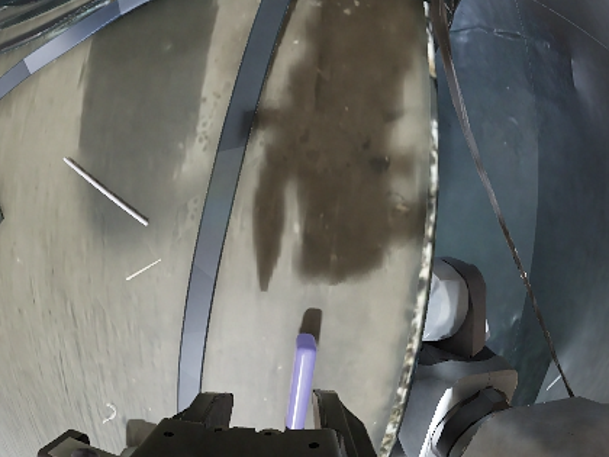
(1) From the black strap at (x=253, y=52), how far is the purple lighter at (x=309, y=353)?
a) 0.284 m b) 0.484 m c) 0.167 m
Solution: c) 0.167 m
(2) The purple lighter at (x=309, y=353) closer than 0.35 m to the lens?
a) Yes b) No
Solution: a) Yes
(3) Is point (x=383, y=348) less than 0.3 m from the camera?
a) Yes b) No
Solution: a) Yes
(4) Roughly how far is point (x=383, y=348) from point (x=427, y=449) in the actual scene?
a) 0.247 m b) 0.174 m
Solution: b) 0.174 m
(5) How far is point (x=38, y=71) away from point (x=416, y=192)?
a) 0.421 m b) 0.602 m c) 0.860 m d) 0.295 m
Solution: d) 0.295 m
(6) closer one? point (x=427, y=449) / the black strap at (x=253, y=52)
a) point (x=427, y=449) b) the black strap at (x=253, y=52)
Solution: b) the black strap at (x=253, y=52)
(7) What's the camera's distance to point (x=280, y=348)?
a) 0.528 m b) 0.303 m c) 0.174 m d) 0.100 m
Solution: c) 0.174 m
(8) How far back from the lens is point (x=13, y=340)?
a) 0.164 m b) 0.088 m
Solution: a) 0.164 m
